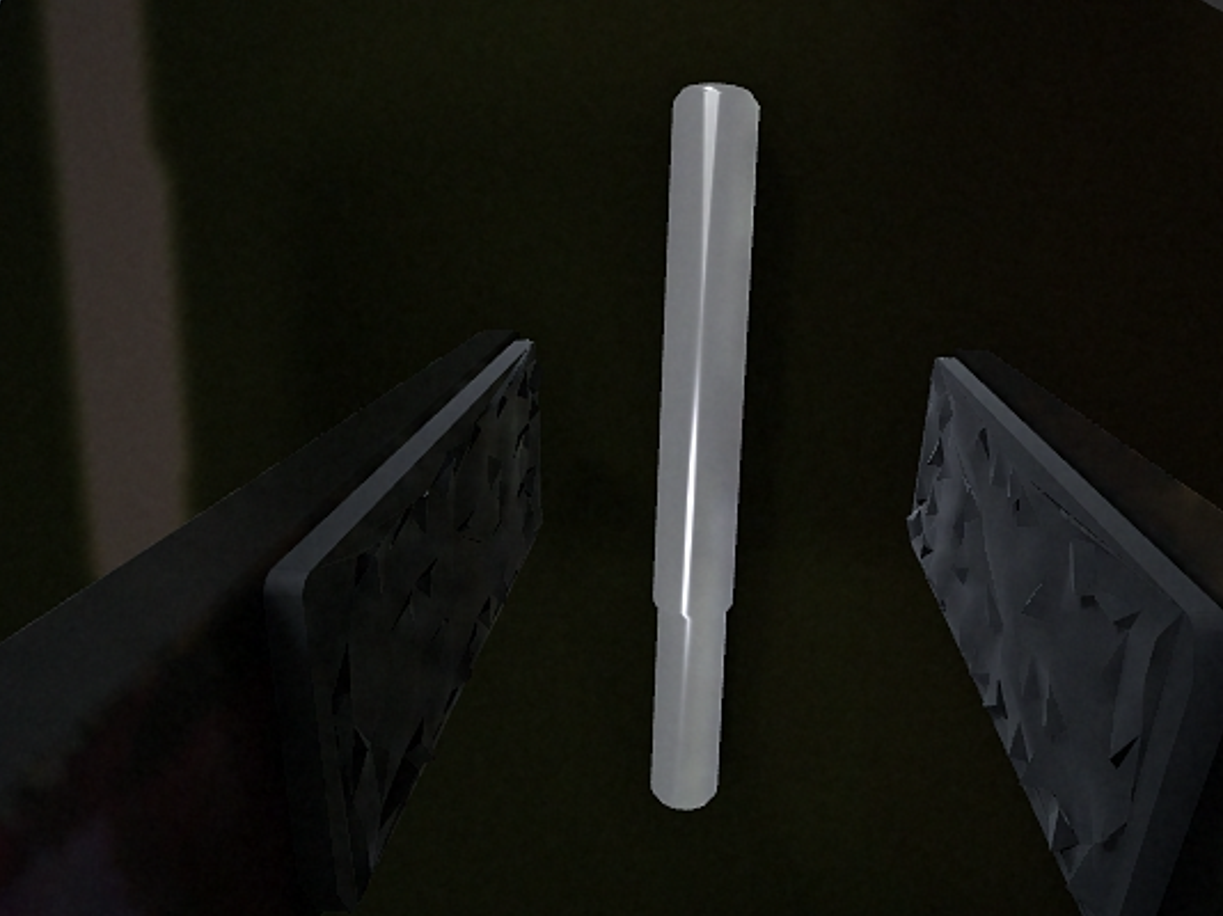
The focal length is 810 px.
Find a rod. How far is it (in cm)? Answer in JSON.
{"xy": [701, 186], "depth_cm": 8.7}
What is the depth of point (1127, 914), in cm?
4.4
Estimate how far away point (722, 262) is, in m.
0.09
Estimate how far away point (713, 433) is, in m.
0.09
